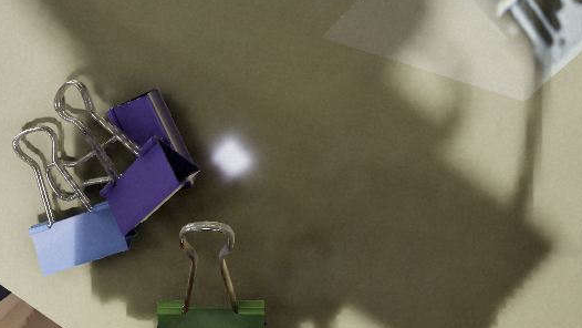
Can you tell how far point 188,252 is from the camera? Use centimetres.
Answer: About 12.9 centimetres
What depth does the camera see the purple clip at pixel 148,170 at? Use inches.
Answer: About 5.7 inches
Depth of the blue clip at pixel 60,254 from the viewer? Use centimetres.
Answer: About 16.0 centimetres
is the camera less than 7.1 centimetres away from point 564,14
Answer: No
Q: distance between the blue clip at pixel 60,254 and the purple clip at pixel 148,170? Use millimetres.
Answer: About 48 millimetres
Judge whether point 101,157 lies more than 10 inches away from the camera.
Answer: No
